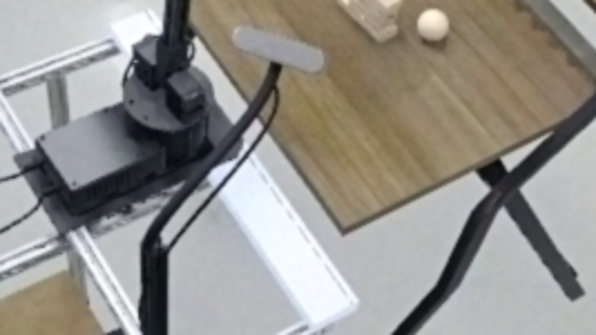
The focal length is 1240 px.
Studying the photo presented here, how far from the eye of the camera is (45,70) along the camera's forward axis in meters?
1.598

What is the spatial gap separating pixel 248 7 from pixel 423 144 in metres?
0.304

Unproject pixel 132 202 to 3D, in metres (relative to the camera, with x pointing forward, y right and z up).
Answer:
(1.463, -0.190, -0.040)

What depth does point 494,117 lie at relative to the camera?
157.4 cm

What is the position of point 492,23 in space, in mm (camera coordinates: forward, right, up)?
(1668, 264, 196)

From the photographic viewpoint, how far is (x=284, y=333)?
140.9 centimetres

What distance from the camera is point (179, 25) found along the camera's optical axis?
1.361 m

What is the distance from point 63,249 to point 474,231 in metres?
0.535

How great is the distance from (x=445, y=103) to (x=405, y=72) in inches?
2.73

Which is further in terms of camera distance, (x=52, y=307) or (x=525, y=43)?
(x=52, y=307)

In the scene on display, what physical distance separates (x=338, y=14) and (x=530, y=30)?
0.263 metres

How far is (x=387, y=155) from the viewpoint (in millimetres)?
1524

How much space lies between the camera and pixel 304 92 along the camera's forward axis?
5.152ft

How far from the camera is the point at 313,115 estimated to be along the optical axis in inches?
61.06

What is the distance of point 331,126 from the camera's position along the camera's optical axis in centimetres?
154.3

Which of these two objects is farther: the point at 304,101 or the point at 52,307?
the point at 52,307

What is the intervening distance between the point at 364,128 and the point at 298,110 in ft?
0.284

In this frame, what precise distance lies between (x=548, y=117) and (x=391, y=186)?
9.51 inches

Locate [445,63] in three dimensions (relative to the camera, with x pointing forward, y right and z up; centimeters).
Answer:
(161.9, 19.3, 13.7)

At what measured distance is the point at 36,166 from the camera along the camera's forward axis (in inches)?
56.49
